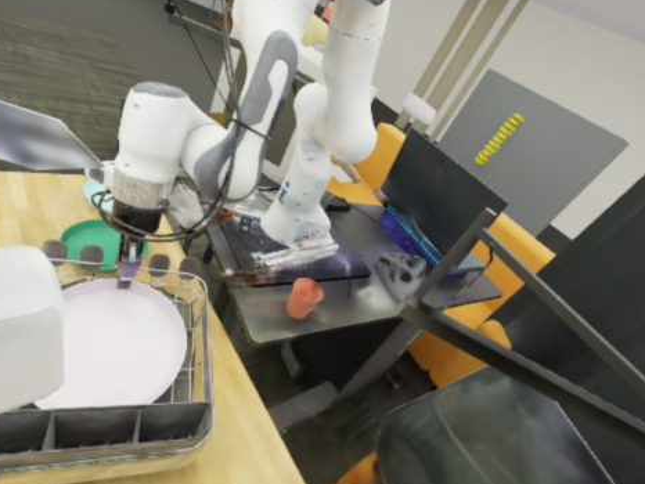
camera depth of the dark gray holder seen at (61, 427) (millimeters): 453
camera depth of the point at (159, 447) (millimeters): 457
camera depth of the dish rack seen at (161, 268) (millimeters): 729
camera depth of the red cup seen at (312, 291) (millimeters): 890
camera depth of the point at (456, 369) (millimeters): 1791
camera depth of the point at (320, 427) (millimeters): 1507
